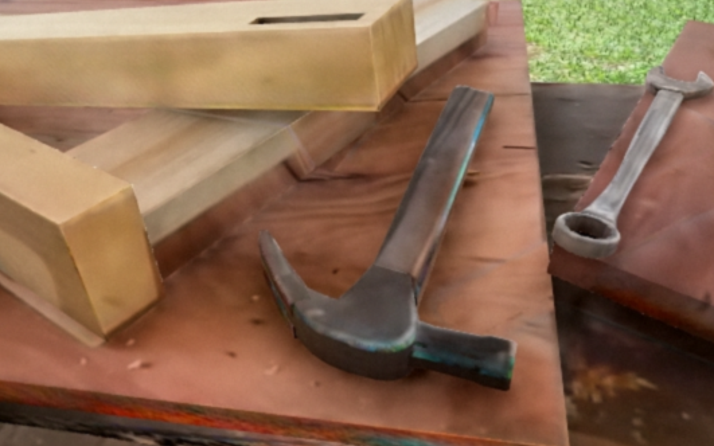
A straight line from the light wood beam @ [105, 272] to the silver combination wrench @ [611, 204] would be 25 cm long.
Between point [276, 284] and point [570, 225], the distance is 15 cm.
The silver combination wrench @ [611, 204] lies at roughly 34 cm from the camera.
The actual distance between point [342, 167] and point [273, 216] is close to 7 cm.
